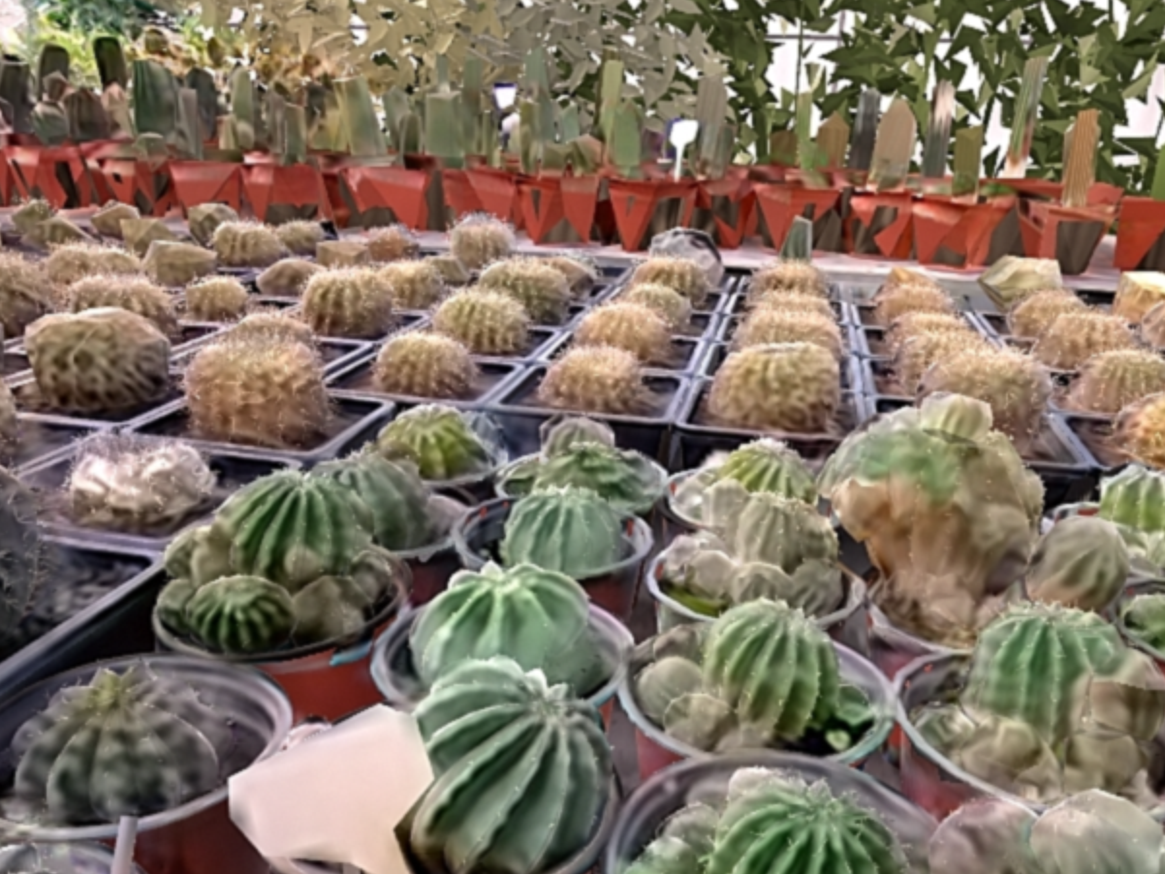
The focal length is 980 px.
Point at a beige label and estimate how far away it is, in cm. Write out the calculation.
Pixel: (355, 799)
Endpoints: (238, 772), (414, 802)
Size in pixels = √((414 − 238)² + (802 − 772)²) = 179 px
Real size ≈ 5.3 cm
Distance from the camera = focal length × real size / size in pixels = 980 × 5.3 / 179 = 29.0 cm
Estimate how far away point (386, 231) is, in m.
1.385
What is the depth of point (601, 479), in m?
0.611
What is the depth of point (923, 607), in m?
0.508
